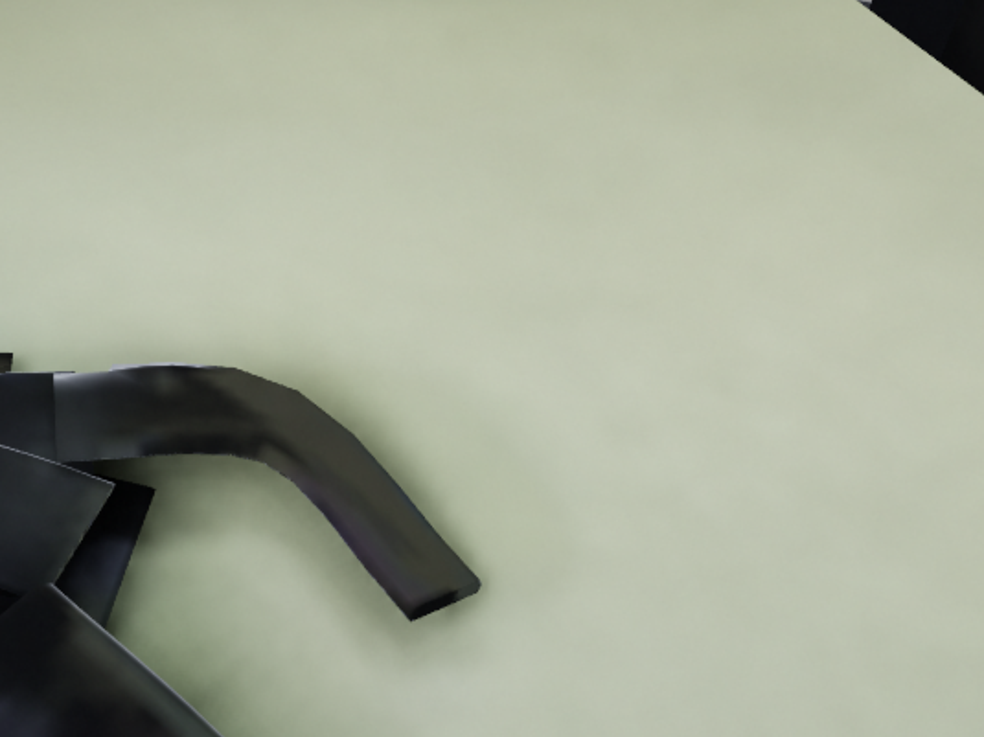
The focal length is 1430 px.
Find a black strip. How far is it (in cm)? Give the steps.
Pixel: (376, 537)
Endpoints: (59, 373), (452, 550)
Size in the image = sqrt((452 - 59)^2 + (550 - 373)^2) = 431 px
Real size ≈ 3.9 cm
Distance = focal length * real size / size in the image = 1430 * 3.9 / 431 = 12.9 cm
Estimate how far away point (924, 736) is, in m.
0.13
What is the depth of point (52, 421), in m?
0.13
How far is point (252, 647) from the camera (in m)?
0.13
